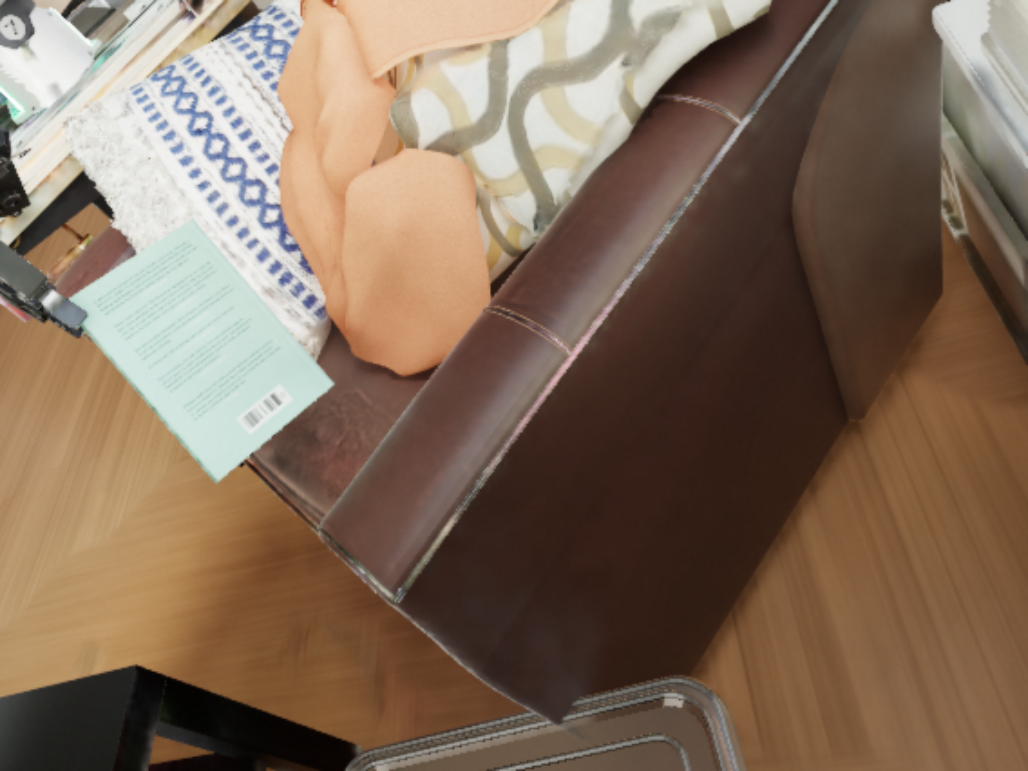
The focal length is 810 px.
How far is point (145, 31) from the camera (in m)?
1.28
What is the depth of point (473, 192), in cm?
81.5
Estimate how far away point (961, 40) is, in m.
0.78
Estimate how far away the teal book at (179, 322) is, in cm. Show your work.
True size: about 23.6 cm
Edge pixels: (126, 260), (275, 434)
Size in pixels = sqrt((275 - 126)^2 + (434 - 260)^2) = 229 px
Distance = focal length * true size / size in pixels = 810 * 23.6 / 229 = 83.5 cm
